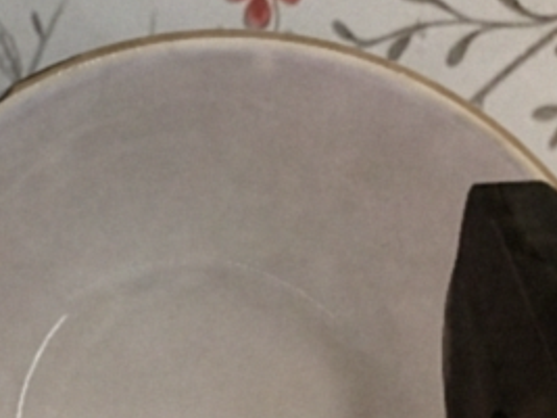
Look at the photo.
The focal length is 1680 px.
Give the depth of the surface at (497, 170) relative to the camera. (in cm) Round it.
24 cm.
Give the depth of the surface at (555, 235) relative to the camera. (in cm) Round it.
9 cm.
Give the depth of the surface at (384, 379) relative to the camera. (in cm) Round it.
28 cm.
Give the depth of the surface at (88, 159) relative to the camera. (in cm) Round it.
26 cm.
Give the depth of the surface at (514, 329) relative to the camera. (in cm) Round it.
9 cm.
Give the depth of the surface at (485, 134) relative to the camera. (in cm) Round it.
23 cm.
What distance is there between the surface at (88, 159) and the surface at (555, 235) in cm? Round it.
17 cm.
